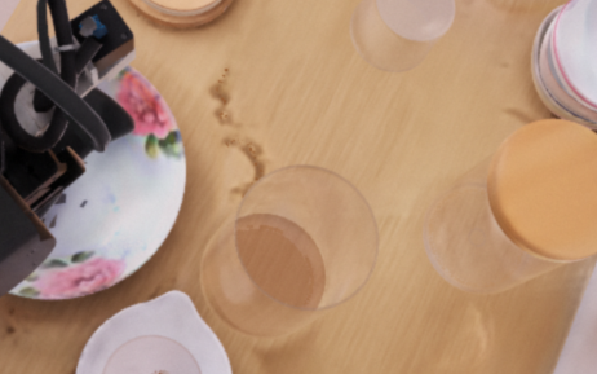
Point column 58, row 165 nearer to the lens than the open glass jar seen at column 304, row 272? (yes/no) yes
Estimate the camera's range to point column 416, row 234. [inches] 38.2 in
Let me check the distance from the open glass jar seen at column 304, row 272 to point column 313, row 356. [inches] 2.6 in
Tell me by how much point column 517, row 67 is farther from the camera than point column 180, row 176. [inches] 5.5 in
i need the depth for the small clear plastic cup seen at column 379, row 22
[inches] 37.3 in
